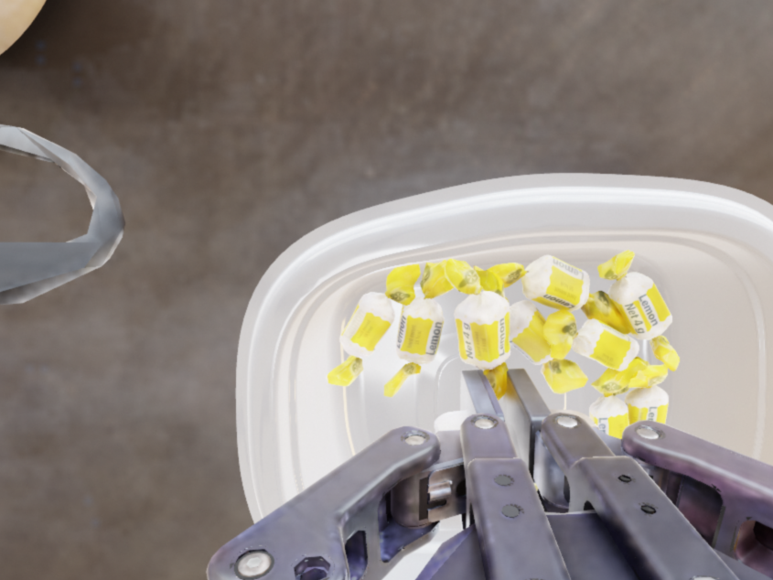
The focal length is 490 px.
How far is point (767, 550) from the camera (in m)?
0.108
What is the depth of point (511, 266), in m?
0.170
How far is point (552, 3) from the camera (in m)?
0.155
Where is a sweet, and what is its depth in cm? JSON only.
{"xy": [473, 329], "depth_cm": 14.9}
